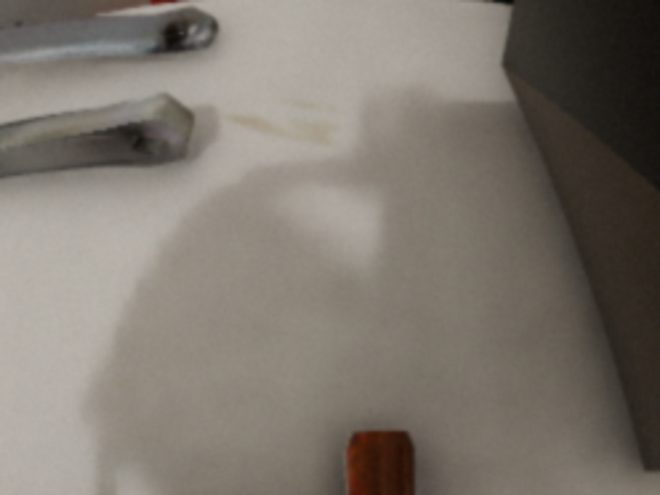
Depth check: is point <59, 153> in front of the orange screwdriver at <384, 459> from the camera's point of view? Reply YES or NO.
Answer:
NO
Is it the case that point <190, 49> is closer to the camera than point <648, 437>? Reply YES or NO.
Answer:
NO
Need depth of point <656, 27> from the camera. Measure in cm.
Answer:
Its depth is about 7.8 centimeters.
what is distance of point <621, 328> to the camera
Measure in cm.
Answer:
Roughly 11.9 centimeters.
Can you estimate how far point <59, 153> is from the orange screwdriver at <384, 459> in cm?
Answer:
15.0 centimeters
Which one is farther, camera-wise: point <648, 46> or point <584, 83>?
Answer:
Point <584, 83> is farther.
